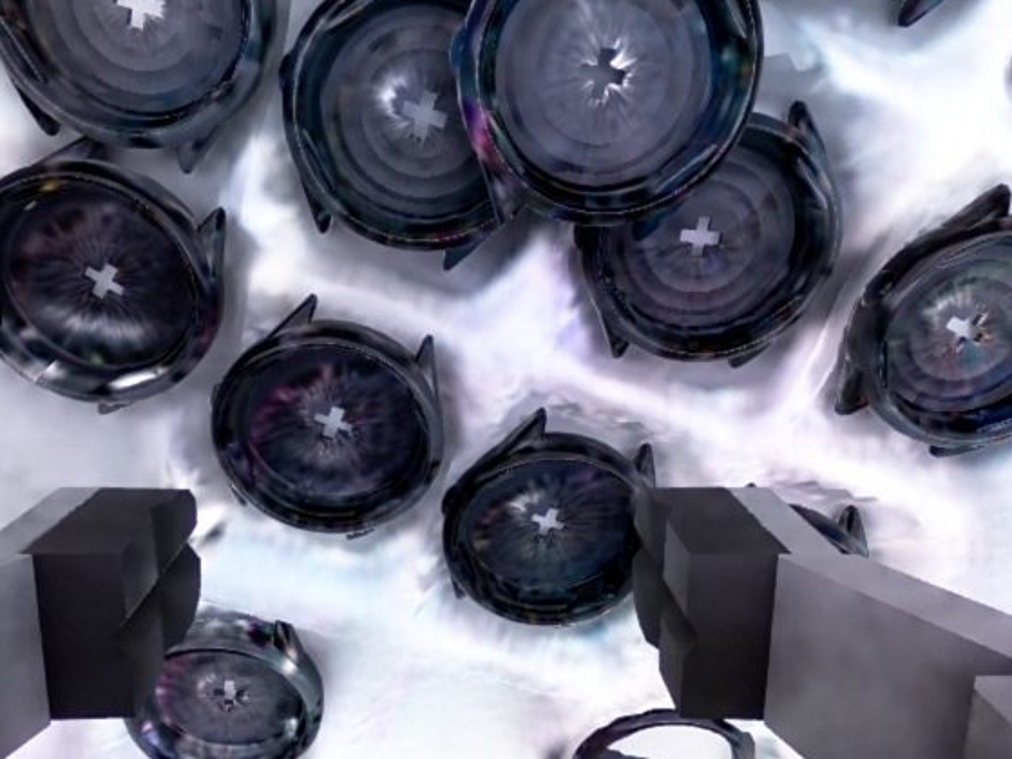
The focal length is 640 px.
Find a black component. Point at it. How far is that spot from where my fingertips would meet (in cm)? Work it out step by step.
Where the fingertips would meet: pixel (416, 537), depth ≈ 8.0 cm
Black component: pixel (611, 163), depth ≈ 10.5 cm
Ahead = object depth - fingertip depth = 10.5 - 8.0 = 2.5 cm
Right of the fingertips ≈ 3.1 cm
Down from the fingertips ≈ -5.2 cm
Straight-line distance = sqrt(ahead^2 + right^2 + down^2) = sqrt(2.5^2 + 3.1^2 + (-5.2)^2) = 6.5 cm
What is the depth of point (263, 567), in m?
0.14
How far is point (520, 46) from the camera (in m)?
0.10
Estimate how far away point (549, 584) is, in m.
0.14
